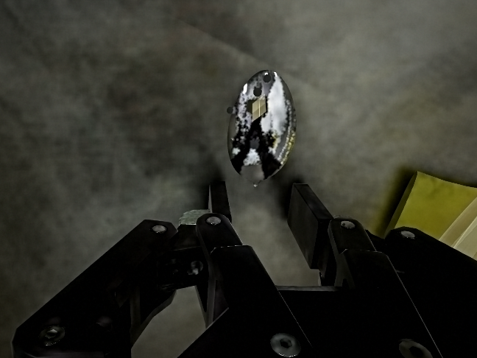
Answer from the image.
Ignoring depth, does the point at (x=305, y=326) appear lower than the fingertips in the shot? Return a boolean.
true
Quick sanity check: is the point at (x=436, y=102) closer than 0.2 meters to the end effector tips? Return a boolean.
true
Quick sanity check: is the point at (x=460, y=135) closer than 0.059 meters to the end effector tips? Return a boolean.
false
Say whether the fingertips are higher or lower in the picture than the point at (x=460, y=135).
lower
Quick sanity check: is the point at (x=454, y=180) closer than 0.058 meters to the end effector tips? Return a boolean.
false
